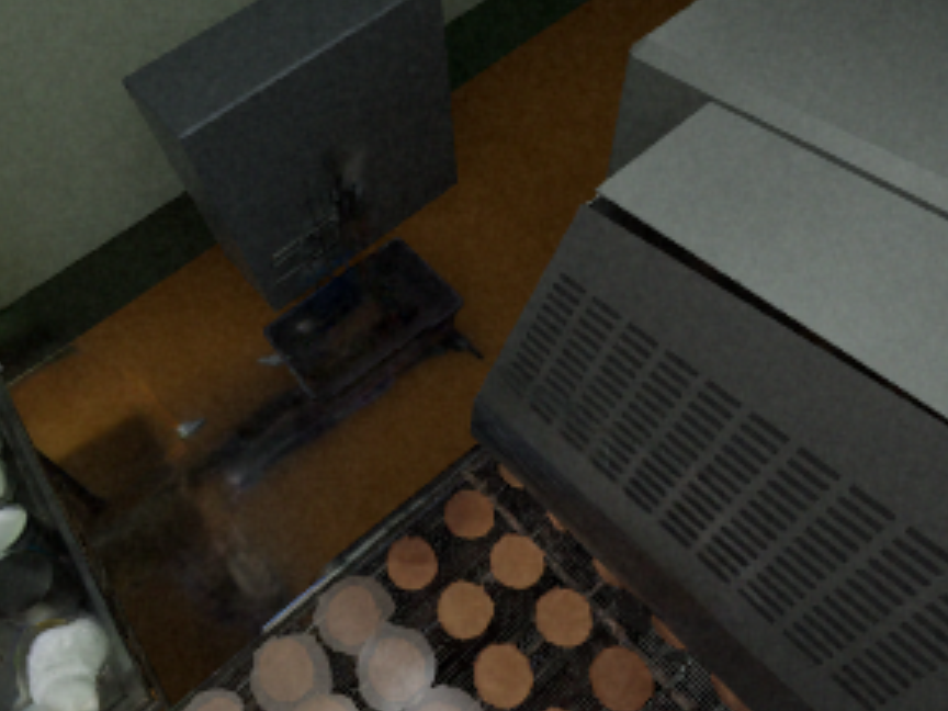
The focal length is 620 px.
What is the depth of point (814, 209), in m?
0.751
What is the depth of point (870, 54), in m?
0.826
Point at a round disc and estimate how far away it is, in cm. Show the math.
Position in the image: (294, 692)
Edges: (250, 676), (331, 676)
Span in pixels = 331 - 250 = 81 px
Physical span ~ 13.7 cm
Distance from the camera = focal length * physical span / span in pixels = 620 * 13.7 / 81 = 104.9 cm
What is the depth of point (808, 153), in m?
0.795
